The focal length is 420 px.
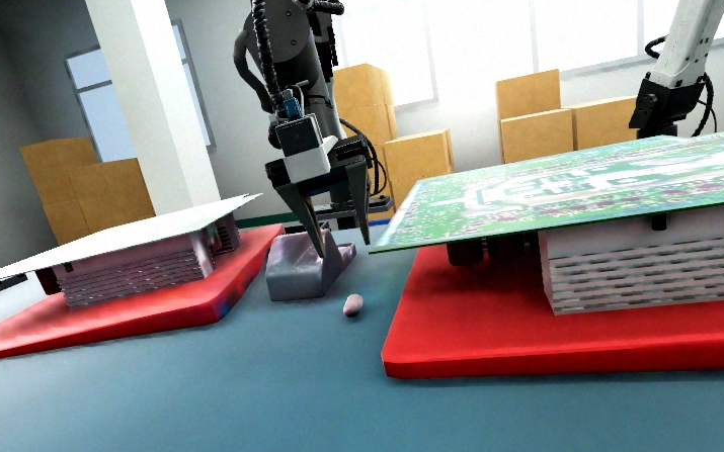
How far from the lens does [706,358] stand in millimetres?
234

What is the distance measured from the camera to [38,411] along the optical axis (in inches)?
13.34

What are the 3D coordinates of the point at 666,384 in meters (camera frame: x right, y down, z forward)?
(0.173, 0.091, 0.233)

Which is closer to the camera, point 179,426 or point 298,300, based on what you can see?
point 179,426

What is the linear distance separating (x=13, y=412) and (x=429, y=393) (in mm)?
348

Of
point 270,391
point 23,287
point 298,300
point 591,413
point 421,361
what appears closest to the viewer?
point 591,413

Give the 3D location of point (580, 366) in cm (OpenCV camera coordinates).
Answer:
(13.4, 8.7, 25.2)

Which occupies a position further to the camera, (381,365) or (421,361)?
(381,365)

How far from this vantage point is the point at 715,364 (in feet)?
0.769

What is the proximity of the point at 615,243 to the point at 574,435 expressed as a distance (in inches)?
5.17

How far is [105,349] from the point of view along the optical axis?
0.440m

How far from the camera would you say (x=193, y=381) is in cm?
33.8

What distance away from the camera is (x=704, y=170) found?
32.2 centimetres

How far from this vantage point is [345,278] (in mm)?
516

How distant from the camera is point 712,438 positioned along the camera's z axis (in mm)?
193

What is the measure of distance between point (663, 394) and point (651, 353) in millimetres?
24

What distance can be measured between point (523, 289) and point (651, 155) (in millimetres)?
212
